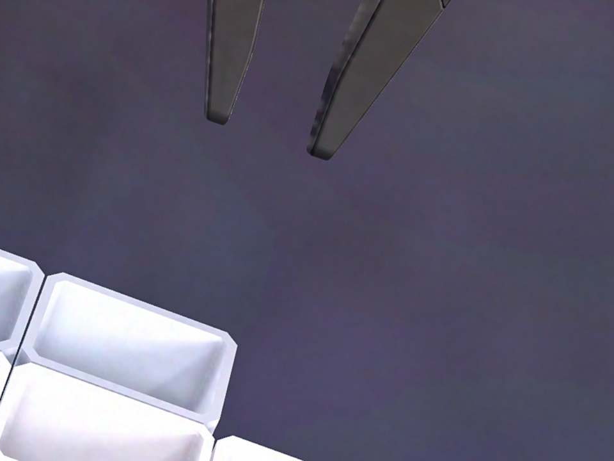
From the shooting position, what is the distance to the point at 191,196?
19.23 inches

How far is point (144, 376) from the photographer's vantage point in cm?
39.2

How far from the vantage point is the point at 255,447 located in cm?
36.7

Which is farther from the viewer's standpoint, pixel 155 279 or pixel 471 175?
pixel 471 175

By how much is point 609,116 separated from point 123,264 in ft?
0.558

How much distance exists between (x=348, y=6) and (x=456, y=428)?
15.2 centimetres

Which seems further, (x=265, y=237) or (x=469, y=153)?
(x=469, y=153)

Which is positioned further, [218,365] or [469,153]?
[469,153]

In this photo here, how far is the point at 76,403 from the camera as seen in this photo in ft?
1.197

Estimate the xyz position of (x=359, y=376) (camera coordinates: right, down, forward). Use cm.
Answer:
(1.1, 3.2, 46.3)

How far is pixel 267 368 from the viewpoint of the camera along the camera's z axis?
0.455 metres

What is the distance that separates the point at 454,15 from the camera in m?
0.586

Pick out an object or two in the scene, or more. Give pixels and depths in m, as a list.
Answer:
- empty case (167, 374): 0.392 m

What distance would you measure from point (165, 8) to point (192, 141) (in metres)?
0.052

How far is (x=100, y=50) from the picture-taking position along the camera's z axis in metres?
0.517

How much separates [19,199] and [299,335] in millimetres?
68

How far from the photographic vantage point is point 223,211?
0.488 metres

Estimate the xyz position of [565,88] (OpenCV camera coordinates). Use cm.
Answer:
(7.0, -3.8, 57.8)
